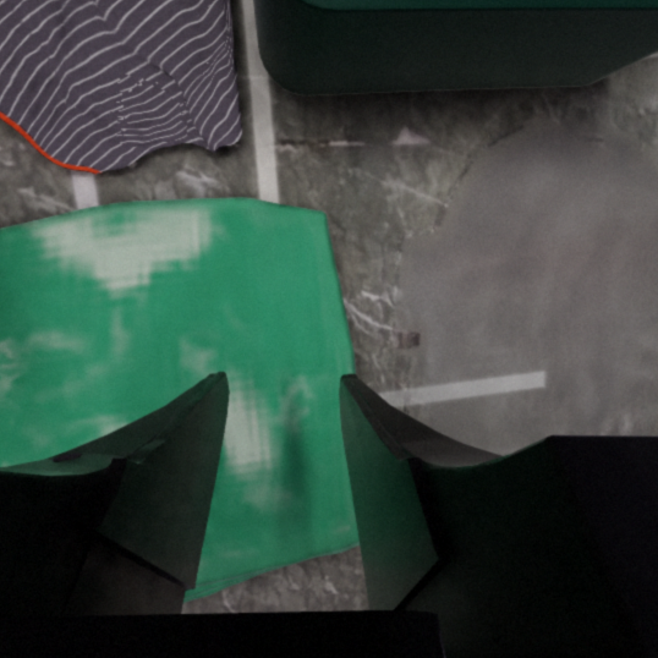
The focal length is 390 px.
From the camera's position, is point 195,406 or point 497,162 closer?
point 195,406

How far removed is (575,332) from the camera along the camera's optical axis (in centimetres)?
29.6

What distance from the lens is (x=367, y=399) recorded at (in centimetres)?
11.2

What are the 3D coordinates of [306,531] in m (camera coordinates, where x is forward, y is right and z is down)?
(0.262, -0.017, 0.136)

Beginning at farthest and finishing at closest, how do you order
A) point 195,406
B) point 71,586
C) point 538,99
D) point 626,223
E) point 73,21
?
point 626,223 → point 538,99 → point 73,21 → point 195,406 → point 71,586

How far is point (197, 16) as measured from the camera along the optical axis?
204mm

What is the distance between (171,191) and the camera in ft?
0.715

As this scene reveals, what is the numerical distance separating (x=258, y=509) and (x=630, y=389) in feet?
0.958

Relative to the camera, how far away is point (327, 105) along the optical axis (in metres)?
0.231

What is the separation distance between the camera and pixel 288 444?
0.818 feet

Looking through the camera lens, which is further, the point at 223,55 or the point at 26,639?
the point at 223,55

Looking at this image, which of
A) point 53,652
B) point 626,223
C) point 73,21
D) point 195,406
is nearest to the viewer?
point 53,652

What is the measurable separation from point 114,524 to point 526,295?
28.6 cm

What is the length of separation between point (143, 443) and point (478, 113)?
271 mm

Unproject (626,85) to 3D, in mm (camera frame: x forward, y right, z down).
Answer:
(274, 196, -162)

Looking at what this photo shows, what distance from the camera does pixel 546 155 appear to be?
0.882 feet

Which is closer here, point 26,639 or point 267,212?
point 26,639

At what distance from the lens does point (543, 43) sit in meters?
0.193

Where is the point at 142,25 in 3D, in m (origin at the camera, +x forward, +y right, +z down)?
(0.197, -0.097, -0.157)

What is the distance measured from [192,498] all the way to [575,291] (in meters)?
0.292

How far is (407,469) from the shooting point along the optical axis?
6.4 centimetres

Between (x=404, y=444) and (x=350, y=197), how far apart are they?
195mm

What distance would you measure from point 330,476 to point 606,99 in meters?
0.309
